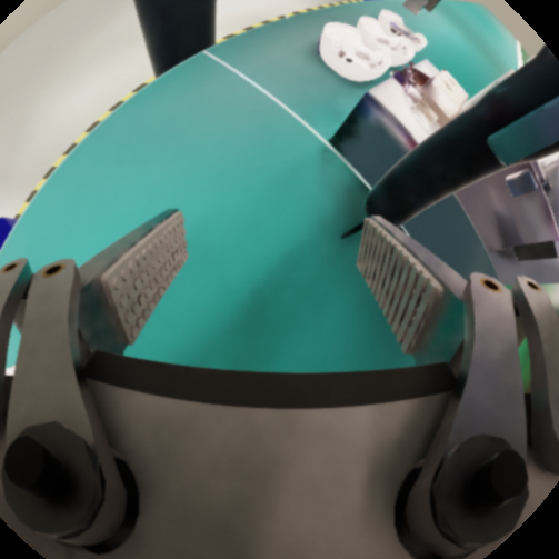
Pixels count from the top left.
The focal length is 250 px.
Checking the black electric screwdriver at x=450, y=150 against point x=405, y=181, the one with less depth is the black electric screwdriver at x=450, y=150.
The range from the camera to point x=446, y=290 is 4.8 centimetres.
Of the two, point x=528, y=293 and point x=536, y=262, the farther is point x=536, y=262.
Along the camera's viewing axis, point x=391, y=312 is 7.0 centimetres out.
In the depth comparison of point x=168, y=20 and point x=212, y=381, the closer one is point x=212, y=381.
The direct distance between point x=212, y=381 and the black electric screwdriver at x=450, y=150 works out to 12.8 centimetres.
